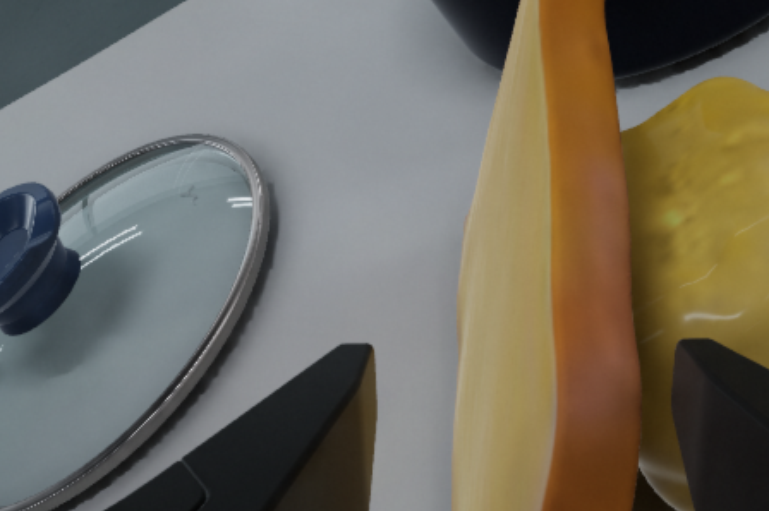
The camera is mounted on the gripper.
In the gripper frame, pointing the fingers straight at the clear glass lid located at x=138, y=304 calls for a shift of 119 mm to the left and 74 mm down.
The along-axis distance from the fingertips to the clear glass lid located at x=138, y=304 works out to 183 mm.
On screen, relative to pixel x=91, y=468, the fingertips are higher.
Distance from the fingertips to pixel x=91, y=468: 218 mm.
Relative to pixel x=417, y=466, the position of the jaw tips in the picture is higher.
